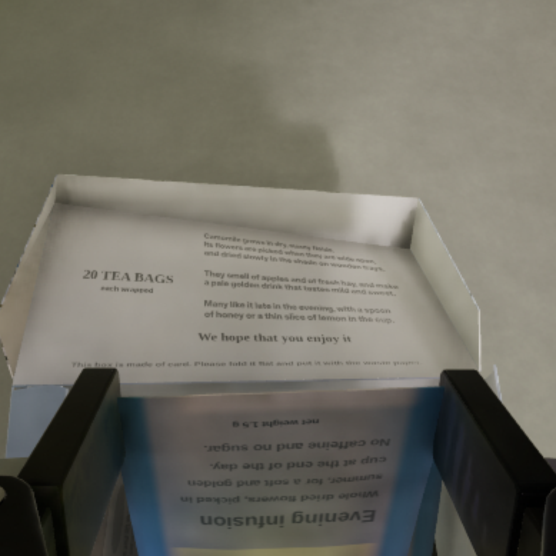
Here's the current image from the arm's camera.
Which is nearer in depth, the tea sachet located at (266, 519) or pixel (510, 303)?
tea sachet located at (266, 519)
Which is nearer in depth, pixel (9, 135) or pixel (303, 299)?
pixel (303, 299)
Which is nearer in depth, pixel (412, 280) or pixel (368, 132)?
pixel (412, 280)
Could you check if pixel (359, 323) is closer to the camera than 0.08 m?
no
